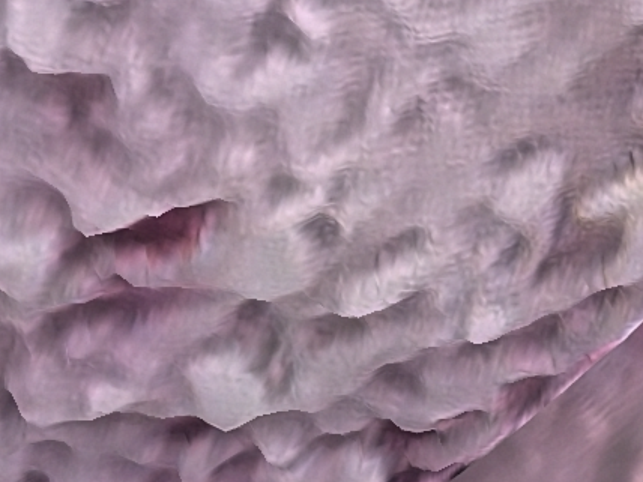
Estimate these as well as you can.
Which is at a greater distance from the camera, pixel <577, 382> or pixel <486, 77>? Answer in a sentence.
Of pixel <577, 382> and pixel <486, 77>, the more remote from the camera is pixel <577, 382>.
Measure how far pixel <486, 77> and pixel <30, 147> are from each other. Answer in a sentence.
The segment joining pixel <486, 77> and pixel <30, 147> has a length of 0.067 m.
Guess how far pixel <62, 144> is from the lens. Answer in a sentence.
In camera coordinates, pixel <62, 144> has a depth of 0.164 m.
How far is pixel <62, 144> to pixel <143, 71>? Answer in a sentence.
From pixel <62, 144> to pixel <143, 71> it is 0.015 m.
